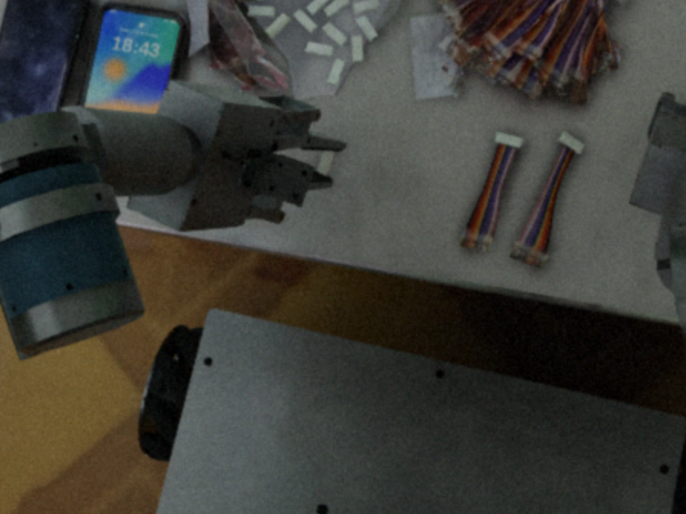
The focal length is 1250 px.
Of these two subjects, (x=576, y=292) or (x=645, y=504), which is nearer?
(x=576, y=292)

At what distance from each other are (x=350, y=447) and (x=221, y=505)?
6.21 inches

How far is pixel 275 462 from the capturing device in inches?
55.60

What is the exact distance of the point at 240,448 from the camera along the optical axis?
142.0cm

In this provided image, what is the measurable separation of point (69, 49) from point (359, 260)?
29.4 centimetres

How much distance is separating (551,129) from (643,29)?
108mm

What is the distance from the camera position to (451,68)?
3.202ft

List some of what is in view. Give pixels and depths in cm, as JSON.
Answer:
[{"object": "multicoloured wire strip", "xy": [474, 235], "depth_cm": 95.1}]

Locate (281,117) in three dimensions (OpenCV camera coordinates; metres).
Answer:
(-0.039, -0.089, 0.796)

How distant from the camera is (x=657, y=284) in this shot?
3.063 ft

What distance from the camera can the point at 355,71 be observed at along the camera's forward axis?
0.990 meters

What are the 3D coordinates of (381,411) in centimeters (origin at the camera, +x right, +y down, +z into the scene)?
(4.4, 17.2, 140.0)

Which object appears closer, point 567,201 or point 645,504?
point 567,201

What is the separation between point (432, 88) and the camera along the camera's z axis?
0.976 meters

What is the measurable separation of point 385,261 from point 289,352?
1.565 feet

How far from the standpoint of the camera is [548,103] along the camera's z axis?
3.158 ft

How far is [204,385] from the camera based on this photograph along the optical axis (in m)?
1.435
